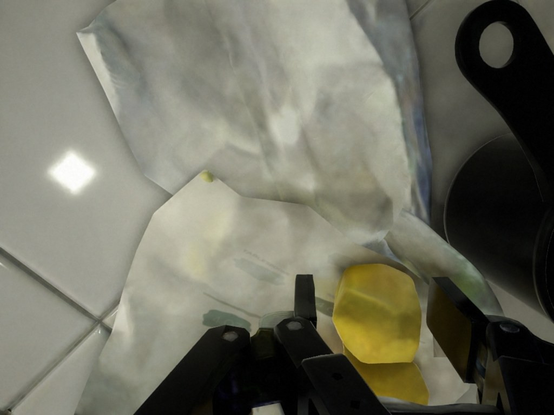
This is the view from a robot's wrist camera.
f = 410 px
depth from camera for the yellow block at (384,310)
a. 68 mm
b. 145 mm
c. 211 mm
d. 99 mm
b
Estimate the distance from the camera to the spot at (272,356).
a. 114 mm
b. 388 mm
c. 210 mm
a
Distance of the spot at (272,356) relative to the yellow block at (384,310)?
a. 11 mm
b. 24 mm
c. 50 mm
c
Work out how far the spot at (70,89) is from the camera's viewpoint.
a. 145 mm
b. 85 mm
a
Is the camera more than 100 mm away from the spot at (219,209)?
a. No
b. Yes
b
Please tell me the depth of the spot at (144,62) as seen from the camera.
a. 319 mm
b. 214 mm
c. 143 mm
c
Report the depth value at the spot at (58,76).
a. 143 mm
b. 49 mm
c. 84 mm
a
